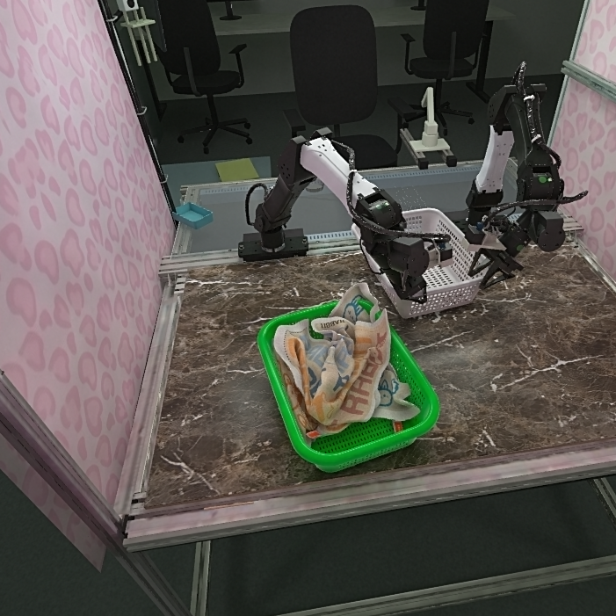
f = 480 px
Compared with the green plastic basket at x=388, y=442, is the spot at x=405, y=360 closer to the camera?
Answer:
No.
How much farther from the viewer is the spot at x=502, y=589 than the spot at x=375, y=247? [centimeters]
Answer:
About 25.6 centimetres.
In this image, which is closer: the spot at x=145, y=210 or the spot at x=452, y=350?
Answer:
The spot at x=452, y=350.
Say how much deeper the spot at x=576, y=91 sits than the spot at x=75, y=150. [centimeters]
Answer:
About 38.1 centimetres.
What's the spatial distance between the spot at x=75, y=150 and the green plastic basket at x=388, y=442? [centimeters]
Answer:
About 80.4 centimetres.
